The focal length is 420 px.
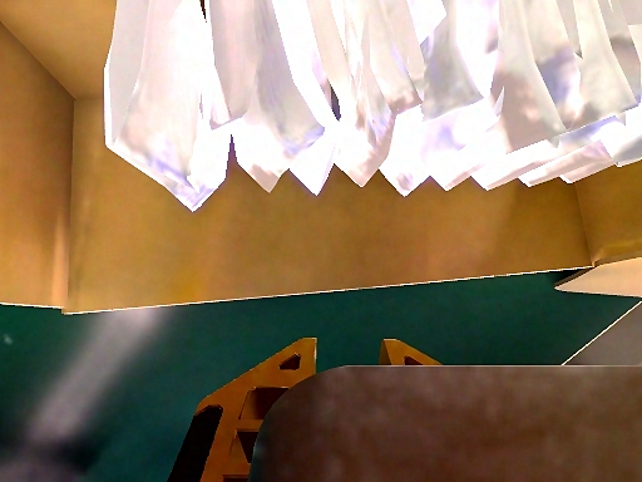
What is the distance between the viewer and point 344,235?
20.8 cm

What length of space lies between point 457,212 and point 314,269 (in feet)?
0.258

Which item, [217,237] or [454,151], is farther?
[217,237]

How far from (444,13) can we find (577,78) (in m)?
0.045

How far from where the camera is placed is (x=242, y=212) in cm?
20.6

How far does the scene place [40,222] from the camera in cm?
17.5

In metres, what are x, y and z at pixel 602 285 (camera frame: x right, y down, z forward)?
(0.179, 0.028, 0.269)

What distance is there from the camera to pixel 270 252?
0.667 ft

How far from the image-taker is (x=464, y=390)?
0.021 meters

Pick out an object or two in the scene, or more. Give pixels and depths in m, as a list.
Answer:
- white packet (257, 116): 0.151 m

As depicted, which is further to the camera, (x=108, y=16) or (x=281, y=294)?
(x=281, y=294)

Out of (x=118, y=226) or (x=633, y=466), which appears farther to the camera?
(x=118, y=226)

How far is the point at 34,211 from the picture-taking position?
0.171m

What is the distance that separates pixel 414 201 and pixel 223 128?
0.325 feet

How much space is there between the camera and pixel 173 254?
19.9 cm

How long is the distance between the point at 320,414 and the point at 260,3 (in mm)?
146

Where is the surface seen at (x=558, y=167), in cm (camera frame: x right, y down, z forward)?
(10.4, -3.2, 18.5)

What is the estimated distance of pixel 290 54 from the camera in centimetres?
15.2
